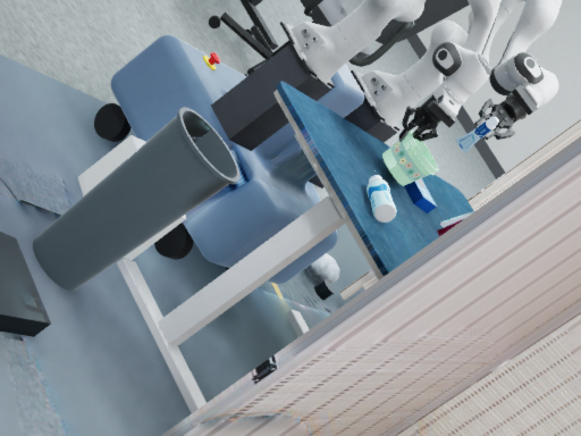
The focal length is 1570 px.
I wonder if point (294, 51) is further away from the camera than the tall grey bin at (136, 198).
yes
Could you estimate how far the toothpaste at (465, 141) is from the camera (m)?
4.86
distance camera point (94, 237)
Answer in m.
4.18
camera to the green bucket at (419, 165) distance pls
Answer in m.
4.71
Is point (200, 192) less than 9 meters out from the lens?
yes
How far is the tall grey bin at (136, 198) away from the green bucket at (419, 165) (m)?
0.99
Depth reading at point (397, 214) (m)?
4.60
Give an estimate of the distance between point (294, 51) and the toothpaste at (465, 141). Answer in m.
0.60
